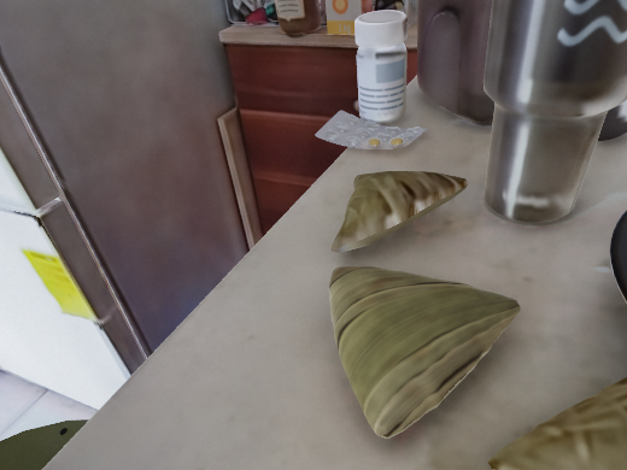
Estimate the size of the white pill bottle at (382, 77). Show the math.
Physical size ≈ 7.7 cm
Edge pixels: (381, 48), (385, 122)
Size in the image = sqrt((385 - 381)^2 + (122 - 48)^2) = 74 px
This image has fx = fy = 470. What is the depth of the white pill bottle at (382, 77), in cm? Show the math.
Distance = focal length * physical size / size in the image = 470 * 7.7 / 74 = 48.9 cm
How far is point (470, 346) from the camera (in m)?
0.231
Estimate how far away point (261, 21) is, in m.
0.962
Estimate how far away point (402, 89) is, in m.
0.519
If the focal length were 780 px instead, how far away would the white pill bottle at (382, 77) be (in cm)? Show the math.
Distance = focal length * physical size / size in the image = 780 * 7.7 / 74 = 81.2 cm
